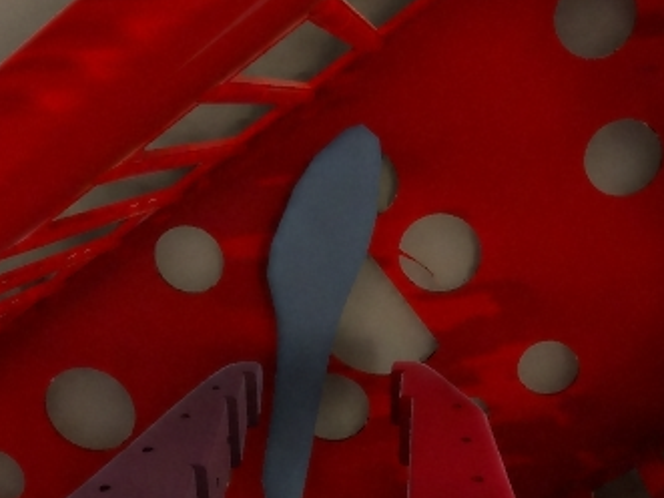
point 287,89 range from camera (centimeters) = 12.4
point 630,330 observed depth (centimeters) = 15.2
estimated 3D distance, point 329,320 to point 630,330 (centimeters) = 5.9
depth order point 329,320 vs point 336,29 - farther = point 329,320
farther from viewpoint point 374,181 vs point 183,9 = point 374,181
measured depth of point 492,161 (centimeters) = 14.6
